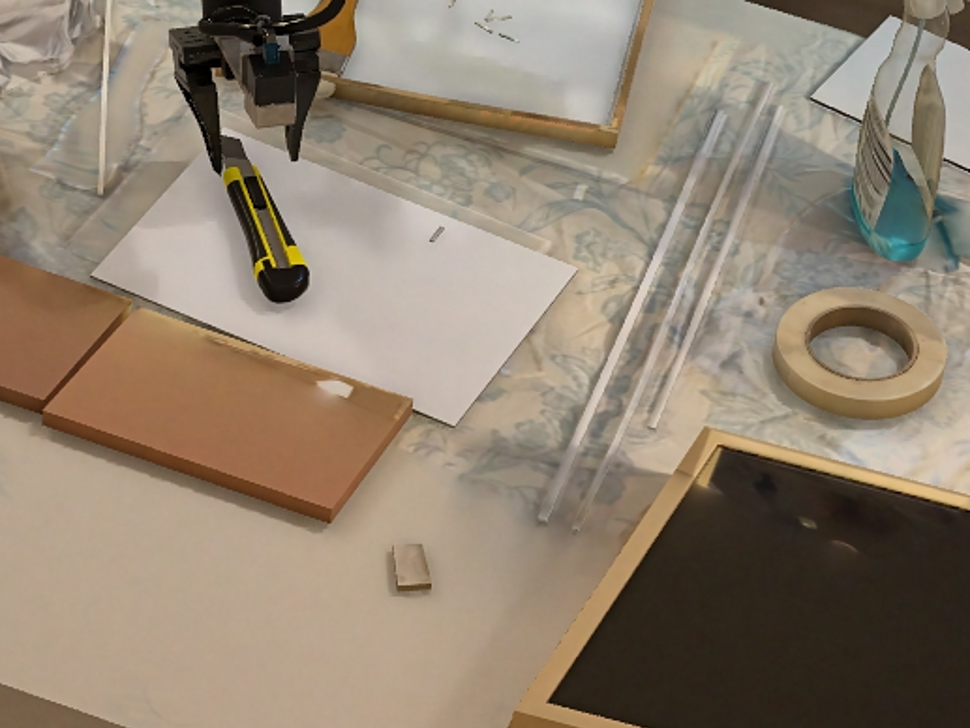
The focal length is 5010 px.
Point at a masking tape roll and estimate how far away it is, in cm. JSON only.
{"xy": [924, 376], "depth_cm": 351.2}
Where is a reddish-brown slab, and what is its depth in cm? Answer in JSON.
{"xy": [282, 439], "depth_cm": 343.4}
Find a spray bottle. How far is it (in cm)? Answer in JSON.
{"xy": [899, 106], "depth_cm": 355.5}
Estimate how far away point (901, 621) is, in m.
3.288
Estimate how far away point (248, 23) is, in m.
3.505
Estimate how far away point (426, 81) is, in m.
3.729
